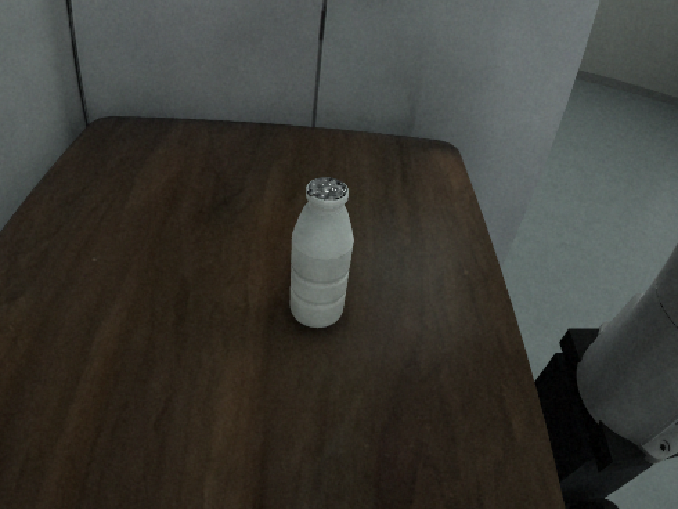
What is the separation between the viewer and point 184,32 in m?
0.583

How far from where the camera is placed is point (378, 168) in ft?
2.028

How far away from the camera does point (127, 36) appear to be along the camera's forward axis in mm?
583

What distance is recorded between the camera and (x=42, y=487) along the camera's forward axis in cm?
26.7

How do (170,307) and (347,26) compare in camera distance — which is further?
(347,26)

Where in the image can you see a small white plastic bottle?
(325, 205)

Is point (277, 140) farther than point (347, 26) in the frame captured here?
Yes

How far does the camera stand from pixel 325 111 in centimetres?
67.0

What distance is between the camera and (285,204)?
1.774ft

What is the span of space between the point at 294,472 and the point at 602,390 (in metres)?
0.309

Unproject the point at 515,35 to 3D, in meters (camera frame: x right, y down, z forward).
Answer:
(0.253, -0.312, 0.575)

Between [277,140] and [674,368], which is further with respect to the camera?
[277,140]

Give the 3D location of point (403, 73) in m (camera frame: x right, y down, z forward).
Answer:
(0.092, -0.260, 0.626)

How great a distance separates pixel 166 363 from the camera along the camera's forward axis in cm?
36.8

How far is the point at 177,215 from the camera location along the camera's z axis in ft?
1.666

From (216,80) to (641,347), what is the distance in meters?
0.641

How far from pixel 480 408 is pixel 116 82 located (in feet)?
2.210

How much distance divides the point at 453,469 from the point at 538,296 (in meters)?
1.343
